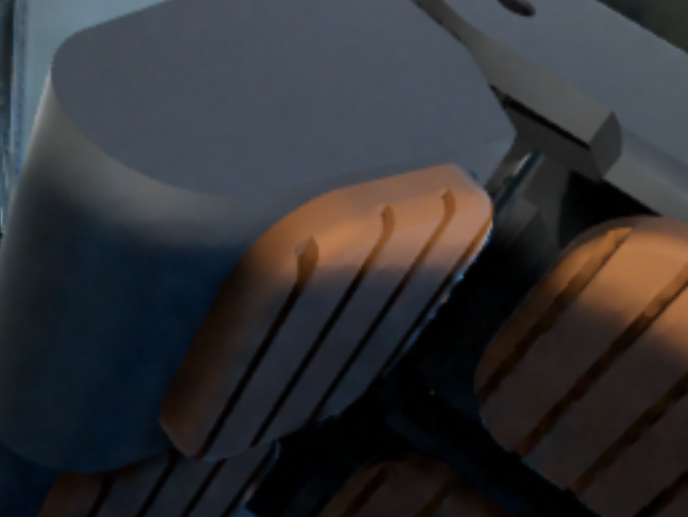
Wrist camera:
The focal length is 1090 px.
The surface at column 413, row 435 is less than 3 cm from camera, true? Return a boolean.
false

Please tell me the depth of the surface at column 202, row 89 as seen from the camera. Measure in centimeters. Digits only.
4.7

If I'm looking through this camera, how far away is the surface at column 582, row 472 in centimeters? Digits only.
6.6

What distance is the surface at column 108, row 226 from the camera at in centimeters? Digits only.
4.3

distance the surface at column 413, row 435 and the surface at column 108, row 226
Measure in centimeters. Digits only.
3.7

